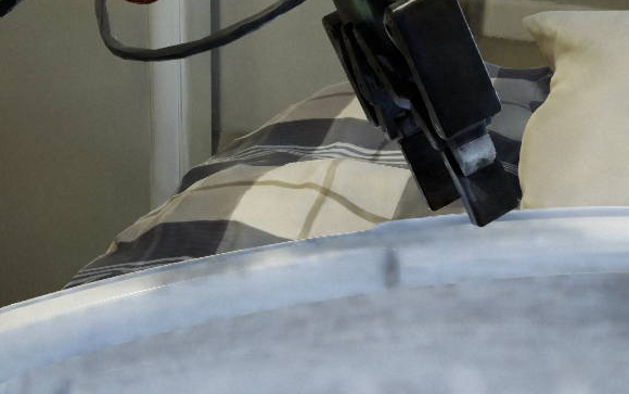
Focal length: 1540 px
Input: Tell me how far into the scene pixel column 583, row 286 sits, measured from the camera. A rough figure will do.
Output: 0.98 m
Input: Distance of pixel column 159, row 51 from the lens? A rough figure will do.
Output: 0.53 m
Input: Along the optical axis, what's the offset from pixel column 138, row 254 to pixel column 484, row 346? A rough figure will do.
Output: -0.61 m
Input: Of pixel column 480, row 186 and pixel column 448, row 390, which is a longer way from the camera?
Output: pixel column 448, row 390
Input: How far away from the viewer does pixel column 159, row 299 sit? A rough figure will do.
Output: 0.66 m
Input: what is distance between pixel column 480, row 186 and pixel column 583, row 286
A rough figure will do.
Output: 0.34 m
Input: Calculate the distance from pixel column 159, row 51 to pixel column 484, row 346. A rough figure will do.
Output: 0.48 m
